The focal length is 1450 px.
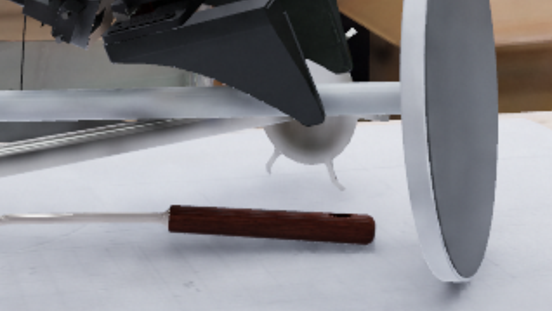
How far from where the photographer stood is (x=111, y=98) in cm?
88.1

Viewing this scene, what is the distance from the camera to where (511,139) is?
3.796 ft

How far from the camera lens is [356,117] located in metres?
0.97

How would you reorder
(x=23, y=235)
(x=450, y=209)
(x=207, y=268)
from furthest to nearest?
(x=23, y=235), (x=207, y=268), (x=450, y=209)

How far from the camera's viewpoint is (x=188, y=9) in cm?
80.1

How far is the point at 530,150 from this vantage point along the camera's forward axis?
1125mm

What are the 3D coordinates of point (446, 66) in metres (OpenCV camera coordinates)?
(0.091, -0.047, 0.768)

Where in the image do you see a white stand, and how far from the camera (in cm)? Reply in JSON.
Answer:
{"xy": [445, 193], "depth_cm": 75.7}

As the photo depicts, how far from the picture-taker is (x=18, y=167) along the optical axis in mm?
799

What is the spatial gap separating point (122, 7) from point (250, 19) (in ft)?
0.26

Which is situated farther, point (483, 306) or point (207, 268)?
point (207, 268)

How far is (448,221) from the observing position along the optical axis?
764 millimetres

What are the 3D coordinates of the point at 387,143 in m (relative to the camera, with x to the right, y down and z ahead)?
(0.088, -0.010, 1.142)

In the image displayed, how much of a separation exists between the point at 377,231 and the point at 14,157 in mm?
242

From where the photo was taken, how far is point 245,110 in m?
0.85

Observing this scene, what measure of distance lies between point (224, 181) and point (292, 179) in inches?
1.89

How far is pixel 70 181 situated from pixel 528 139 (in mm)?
371

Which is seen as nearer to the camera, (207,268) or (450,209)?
(450,209)
